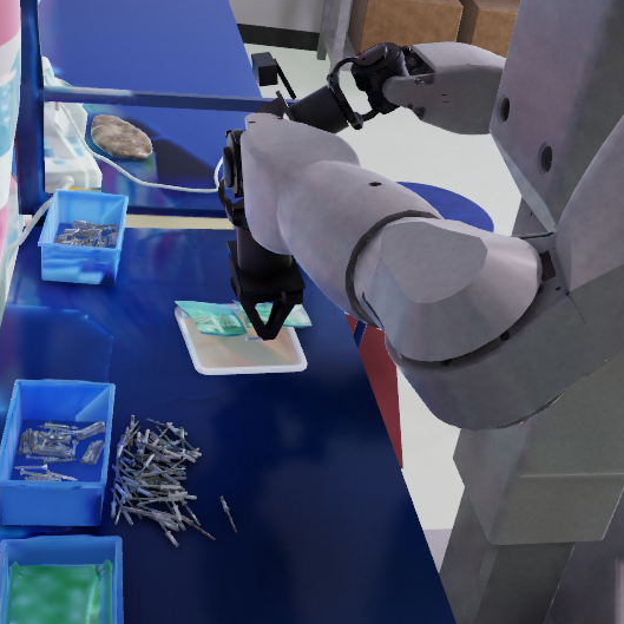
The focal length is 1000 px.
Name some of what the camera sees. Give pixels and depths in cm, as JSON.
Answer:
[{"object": "blue bin", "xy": [84, 499], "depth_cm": 88.1}]

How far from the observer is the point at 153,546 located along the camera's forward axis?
0.888m

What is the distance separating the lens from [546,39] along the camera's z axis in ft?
3.092

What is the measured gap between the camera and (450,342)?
0.587 meters

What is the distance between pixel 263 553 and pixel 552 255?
42.7 cm

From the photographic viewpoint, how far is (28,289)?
1.202 metres

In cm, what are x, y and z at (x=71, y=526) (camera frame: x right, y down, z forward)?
(-21.3, 19.0, 89.6)

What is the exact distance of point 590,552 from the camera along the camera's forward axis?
1.373 m

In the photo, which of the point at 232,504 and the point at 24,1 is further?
the point at 24,1

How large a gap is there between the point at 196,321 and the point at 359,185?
16.89 inches

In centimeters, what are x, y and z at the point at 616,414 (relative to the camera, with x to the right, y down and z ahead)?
(33.8, 11.4, 110.1)

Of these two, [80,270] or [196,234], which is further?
[196,234]

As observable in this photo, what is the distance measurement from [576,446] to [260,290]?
400mm

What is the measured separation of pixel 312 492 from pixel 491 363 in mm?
432

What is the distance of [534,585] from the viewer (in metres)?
1.294

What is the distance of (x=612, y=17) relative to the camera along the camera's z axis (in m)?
0.839

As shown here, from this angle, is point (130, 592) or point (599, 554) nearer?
point (130, 592)

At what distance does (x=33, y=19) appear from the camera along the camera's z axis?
1.210m
